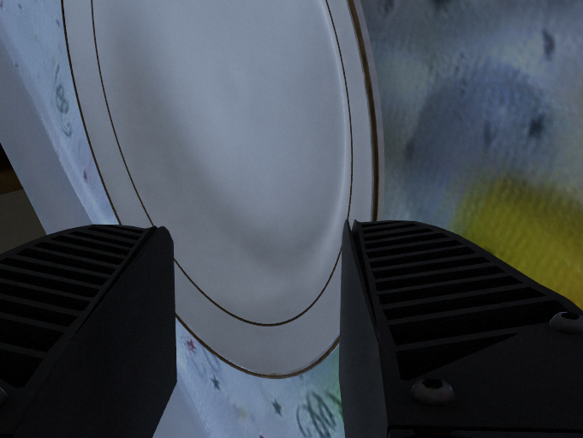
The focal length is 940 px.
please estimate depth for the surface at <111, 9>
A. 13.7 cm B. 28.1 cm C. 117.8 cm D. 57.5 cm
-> B. 28.1 cm
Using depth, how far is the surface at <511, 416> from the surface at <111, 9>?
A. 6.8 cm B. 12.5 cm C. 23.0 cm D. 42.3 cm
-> C. 23.0 cm
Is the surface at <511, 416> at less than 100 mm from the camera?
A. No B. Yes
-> B. Yes
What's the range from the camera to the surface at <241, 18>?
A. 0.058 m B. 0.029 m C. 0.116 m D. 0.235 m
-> D. 0.235 m
